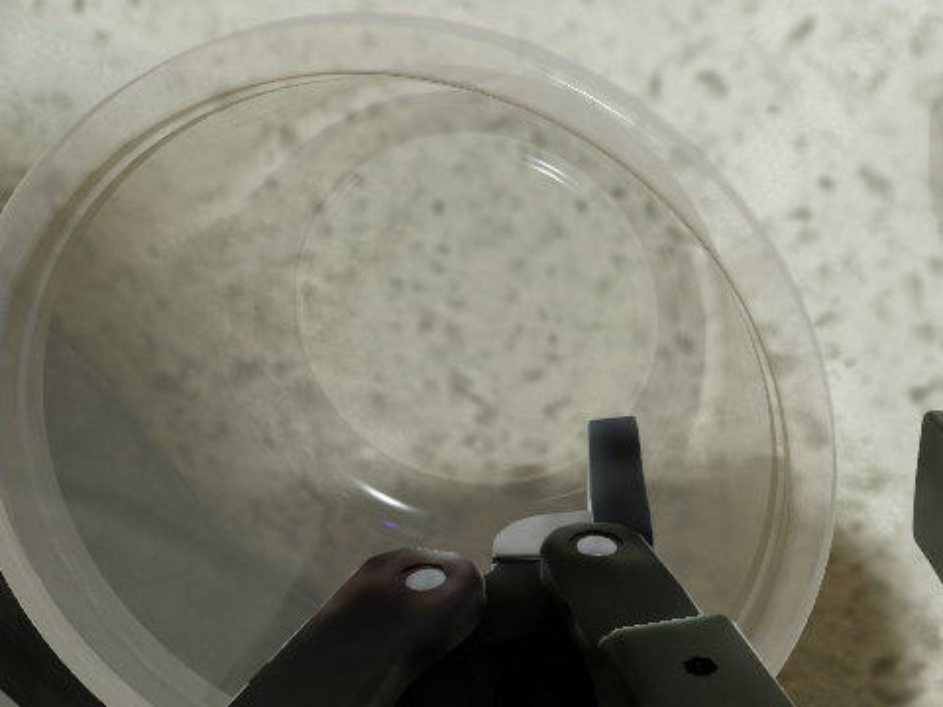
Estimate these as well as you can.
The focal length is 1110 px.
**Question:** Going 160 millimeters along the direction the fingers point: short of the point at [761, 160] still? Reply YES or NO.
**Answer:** NO

